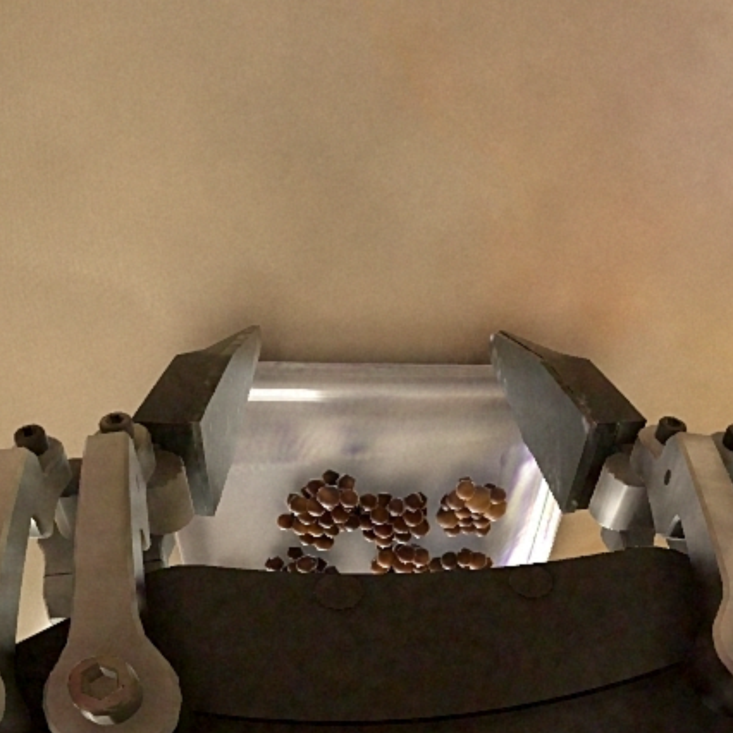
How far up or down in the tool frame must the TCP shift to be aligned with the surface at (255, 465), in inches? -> 1.9 inches down
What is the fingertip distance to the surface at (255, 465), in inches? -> 2.5 inches
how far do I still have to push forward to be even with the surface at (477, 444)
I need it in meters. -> 0.006 meters
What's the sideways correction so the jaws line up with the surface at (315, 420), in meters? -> 0.018 meters to the left
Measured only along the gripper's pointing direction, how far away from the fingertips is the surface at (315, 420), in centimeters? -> 0.6 centimeters
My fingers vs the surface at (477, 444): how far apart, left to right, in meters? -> 0.035 meters to the right
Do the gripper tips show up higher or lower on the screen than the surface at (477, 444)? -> higher
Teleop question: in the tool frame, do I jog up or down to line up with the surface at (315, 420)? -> down
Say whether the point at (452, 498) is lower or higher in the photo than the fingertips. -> lower
